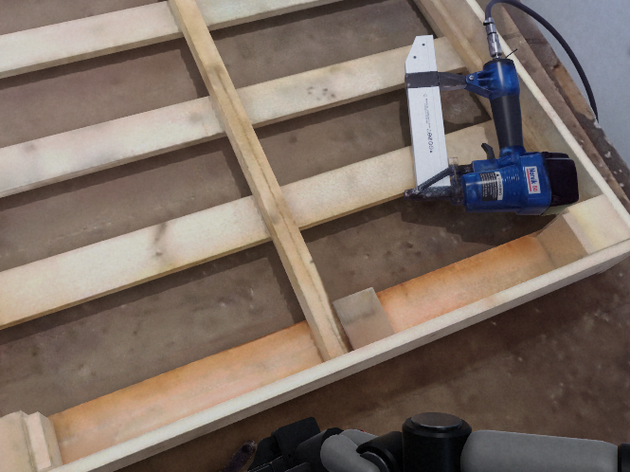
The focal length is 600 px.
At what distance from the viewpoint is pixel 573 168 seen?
1.010 meters

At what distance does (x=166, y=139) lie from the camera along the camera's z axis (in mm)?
1022

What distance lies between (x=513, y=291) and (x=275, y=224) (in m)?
0.371

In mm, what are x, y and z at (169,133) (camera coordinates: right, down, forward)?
(-255, -179, 1028)

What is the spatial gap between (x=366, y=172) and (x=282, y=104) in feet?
0.655

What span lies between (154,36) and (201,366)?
0.635 m

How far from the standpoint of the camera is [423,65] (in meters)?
1.103

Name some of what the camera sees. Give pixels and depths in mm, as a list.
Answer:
- blue nail gun (498, 80): 1076 mm

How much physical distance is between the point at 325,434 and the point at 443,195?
51.6cm

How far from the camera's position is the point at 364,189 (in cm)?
104.4

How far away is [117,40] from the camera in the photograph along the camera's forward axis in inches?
43.16

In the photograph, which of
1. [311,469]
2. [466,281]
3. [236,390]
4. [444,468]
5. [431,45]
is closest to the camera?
[444,468]

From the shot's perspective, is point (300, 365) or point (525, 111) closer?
point (300, 365)

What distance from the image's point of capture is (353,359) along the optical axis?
0.828 meters

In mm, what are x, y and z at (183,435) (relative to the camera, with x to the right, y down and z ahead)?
(-170, 256, 773)

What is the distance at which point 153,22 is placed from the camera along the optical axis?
112.9 centimetres

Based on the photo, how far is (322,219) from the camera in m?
1.006

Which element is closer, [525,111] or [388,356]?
[388,356]
